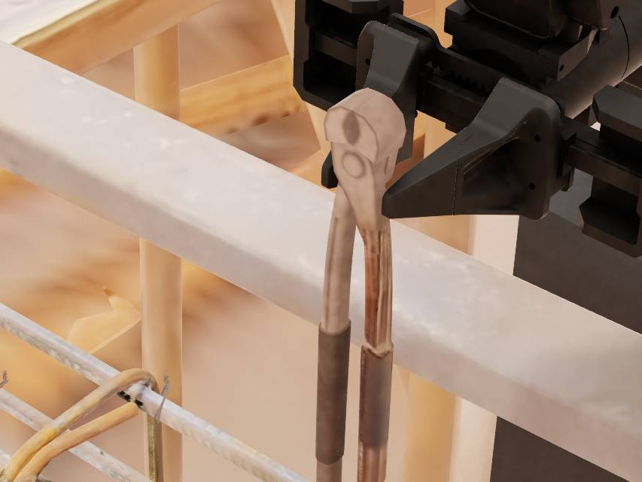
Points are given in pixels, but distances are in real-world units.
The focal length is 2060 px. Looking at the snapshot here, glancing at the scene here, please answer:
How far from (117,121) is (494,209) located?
671 mm

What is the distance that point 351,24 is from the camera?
0.91 m

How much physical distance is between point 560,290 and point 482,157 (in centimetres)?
61.9

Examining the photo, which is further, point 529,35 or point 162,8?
point 162,8

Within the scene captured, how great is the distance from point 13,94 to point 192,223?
202 mm

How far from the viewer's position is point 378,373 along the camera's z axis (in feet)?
2.84

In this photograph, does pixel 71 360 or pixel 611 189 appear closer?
pixel 611 189

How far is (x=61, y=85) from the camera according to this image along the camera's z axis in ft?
4.97

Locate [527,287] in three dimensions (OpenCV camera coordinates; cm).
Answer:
(13.4, 3.0, 134.2)

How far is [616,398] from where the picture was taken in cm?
125.5

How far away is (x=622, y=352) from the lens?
1291 mm

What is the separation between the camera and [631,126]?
31.91 inches

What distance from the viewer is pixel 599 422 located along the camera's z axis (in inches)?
48.86

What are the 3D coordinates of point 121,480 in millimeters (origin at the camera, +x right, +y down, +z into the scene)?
(-108, 130, 1113)

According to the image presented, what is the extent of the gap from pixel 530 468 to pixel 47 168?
425mm

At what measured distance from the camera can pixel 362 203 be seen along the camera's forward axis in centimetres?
82.0

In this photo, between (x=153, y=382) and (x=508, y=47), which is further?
(x=153, y=382)
